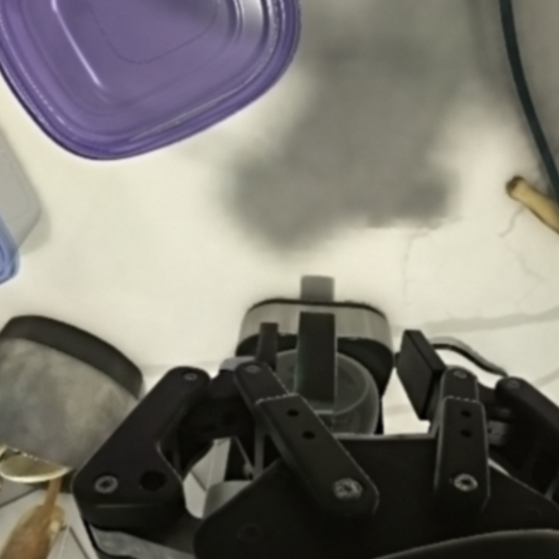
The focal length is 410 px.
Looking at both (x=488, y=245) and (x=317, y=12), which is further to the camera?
(x=488, y=245)

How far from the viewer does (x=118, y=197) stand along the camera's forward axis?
1.015 ft

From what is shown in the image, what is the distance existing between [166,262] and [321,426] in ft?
0.943

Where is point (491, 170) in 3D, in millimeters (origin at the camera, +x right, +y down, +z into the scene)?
(154, -82, 266)

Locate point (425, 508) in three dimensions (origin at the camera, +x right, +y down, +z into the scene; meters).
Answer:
(0.030, 0.047, 0.071)

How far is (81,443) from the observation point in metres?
0.334

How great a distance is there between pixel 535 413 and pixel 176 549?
10.4 centimetres

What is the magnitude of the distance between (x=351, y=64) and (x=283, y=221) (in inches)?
5.10

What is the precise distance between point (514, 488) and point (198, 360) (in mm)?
390

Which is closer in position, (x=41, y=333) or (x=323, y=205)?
(x=323, y=205)

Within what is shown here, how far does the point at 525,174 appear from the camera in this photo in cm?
26.3

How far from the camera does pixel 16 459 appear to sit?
333 mm

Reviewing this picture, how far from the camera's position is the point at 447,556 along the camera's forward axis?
3.6 centimetres

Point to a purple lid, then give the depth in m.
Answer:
(181, 21), 0.180 m

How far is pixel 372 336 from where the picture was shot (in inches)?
12.88

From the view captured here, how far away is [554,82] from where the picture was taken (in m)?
0.215

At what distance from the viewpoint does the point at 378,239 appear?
31.7 centimetres

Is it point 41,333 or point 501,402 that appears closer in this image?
point 501,402
